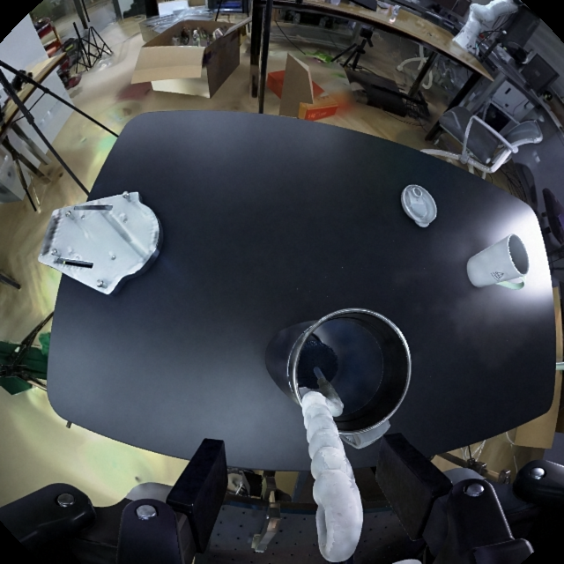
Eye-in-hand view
Tell me whether the point at <181, 317> is above or below the gripper axis in the wrist view, and how far. Round it. Reply in plain English. To line the gripper up with the point at <181, 317> in its own frame, it must move 4cm up.
Left or right: where is the point at <181, 317> relative to the jaws? Reply in plain English. Compared with the jaws, the point at <181, 317> is off to the left.
The point at <382, 320>: left or right of the hand? Reply in plain English. The point at <382, 320> is positioned to the gripper's right.
What's the along-axis gap between the gripper tips and the point at <382, 320>? Round it. Reply in plain English. To be level with the point at <382, 320>, the gripper must still advance 8cm.
Tell me the gap between the fingertips and the point at <96, 411>. Round it. Reply in plain English. The point at <96, 411> sits 42cm from the gripper's fingertips.
Along the gripper frame's vertical axis, how far is the point at <382, 320> from where the gripper points? Round it. Reply in plain English. The up/down offset of the point at <382, 320> from the tool axis, in the gripper's frame, is 5cm up.
Teleop check — nudging the hand 20cm forward, would it still be short of the point at <181, 317>? Write 1 for yes and 0 for no. 1
